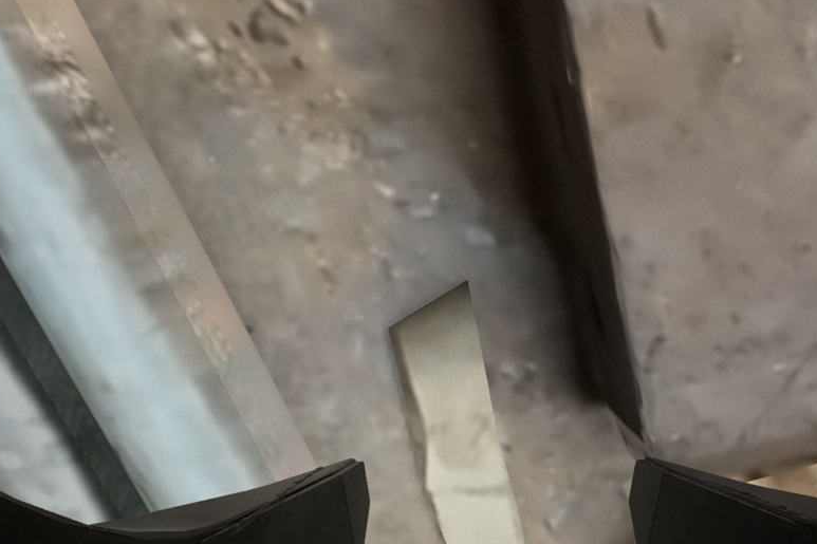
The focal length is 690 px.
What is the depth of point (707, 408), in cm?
19.4
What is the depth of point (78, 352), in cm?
18.1
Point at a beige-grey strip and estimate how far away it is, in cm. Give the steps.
Pixel: (466, 480)
Edges: (421, 470), (502, 451)
Size in the image = sqrt((502 - 421)^2 + (470 - 451)^2) = 83 px
True size ≈ 2.9 cm
Distance from the camera = focal length * true size / size in the image = 690 * 2.9 / 83 = 24.1 cm
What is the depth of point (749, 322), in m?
0.192
